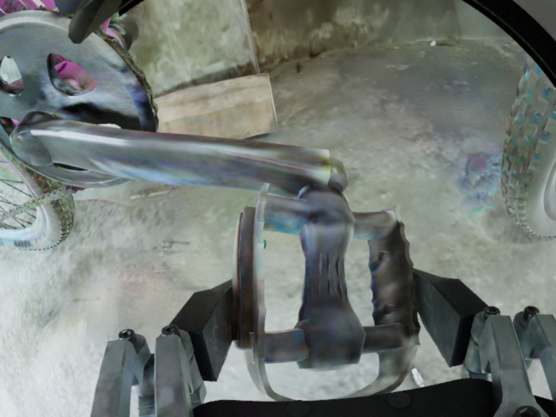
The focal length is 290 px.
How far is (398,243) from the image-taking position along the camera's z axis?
12.0 centimetres

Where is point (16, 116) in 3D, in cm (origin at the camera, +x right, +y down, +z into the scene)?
(-17.8, -6.2, 13.4)

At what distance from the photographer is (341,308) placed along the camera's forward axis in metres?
0.10

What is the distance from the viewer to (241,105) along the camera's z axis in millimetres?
413

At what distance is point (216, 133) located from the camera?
46.1 cm

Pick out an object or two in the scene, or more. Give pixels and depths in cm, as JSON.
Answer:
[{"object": "bicycle", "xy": [77, 89], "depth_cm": 13.6}]

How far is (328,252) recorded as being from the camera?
11.4 cm

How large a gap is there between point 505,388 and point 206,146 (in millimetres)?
128

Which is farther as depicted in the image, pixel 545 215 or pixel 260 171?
pixel 545 215

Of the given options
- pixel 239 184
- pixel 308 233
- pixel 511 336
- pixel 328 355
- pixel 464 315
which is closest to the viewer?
pixel 511 336

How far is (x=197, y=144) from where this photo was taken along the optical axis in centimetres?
12.2

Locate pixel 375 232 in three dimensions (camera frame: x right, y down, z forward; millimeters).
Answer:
(44, 11, 126)

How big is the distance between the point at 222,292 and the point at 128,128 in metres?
0.12

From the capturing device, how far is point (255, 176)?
133 mm

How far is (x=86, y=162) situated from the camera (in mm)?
135

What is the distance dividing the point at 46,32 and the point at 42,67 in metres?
0.02

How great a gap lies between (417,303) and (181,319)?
89 mm

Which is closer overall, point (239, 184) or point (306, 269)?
point (306, 269)
